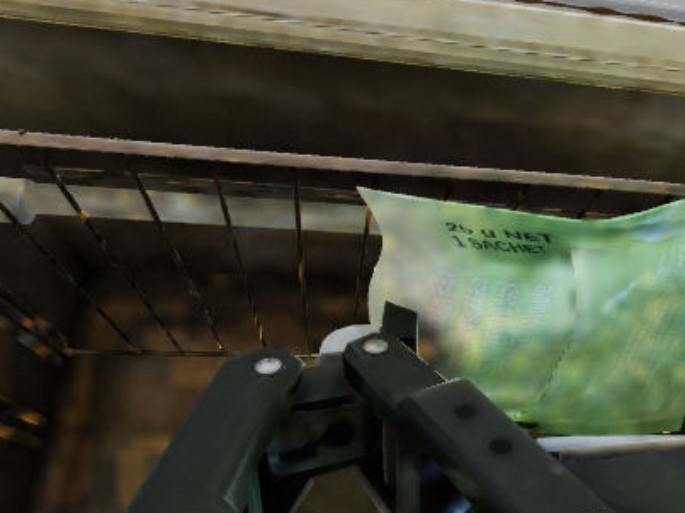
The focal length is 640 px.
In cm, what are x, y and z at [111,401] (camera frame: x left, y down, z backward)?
(10.4, 6.7, -32.6)

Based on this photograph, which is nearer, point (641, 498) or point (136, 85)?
point (641, 498)

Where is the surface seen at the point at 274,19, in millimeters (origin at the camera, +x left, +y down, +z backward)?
(16, -58, -160)

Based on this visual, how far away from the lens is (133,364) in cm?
33.3

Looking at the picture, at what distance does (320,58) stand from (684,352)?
0.126 metres

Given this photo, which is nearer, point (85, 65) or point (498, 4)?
point (498, 4)

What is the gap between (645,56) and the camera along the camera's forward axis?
16.1 centimetres

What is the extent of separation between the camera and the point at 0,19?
185 mm

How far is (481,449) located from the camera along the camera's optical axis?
8.5cm

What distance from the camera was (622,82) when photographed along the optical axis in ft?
0.554

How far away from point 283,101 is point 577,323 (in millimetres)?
122

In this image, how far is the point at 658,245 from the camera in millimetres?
121

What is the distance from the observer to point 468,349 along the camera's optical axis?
0.134 metres

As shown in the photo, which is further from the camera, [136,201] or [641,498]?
[136,201]

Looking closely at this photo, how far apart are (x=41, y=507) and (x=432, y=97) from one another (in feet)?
0.811

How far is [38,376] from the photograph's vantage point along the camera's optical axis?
31.0 centimetres

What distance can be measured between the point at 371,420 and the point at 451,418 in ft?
0.095
